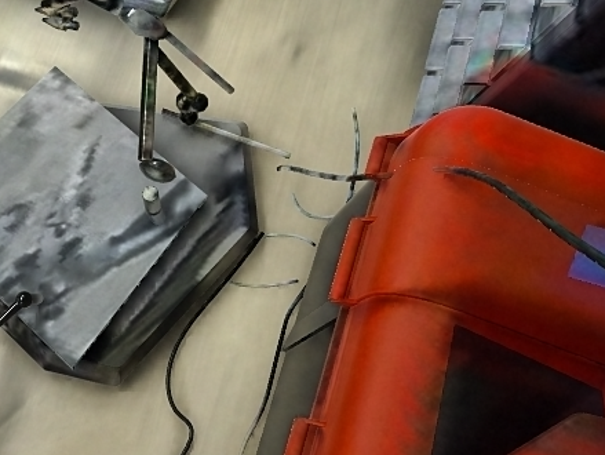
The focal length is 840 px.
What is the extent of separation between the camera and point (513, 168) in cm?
43.4

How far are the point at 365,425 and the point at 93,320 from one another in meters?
0.218

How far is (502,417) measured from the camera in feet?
1.294

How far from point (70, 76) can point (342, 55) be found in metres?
0.215

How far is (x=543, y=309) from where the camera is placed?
41.3 centimetres

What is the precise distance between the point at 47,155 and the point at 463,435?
32.5 cm

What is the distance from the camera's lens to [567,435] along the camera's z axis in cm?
39.5

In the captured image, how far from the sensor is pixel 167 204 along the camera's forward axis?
565mm

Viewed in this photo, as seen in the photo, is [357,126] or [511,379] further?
[357,126]

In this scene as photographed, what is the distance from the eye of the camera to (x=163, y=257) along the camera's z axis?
56.7 cm

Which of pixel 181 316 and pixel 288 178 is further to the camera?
pixel 288 178

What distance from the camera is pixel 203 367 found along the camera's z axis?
0.580 metres

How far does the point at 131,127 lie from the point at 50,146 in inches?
2.40

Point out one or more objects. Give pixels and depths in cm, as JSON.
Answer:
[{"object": "mottled grey slab", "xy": [57, 155], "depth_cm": 55.4}]

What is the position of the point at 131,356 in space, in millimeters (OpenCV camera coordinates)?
(-112, 84, 545)

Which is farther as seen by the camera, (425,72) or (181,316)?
(425,72)

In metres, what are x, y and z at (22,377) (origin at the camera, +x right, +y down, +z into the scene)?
(-0.185, 0.099, 0.546)

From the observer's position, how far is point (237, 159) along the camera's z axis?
0.601m
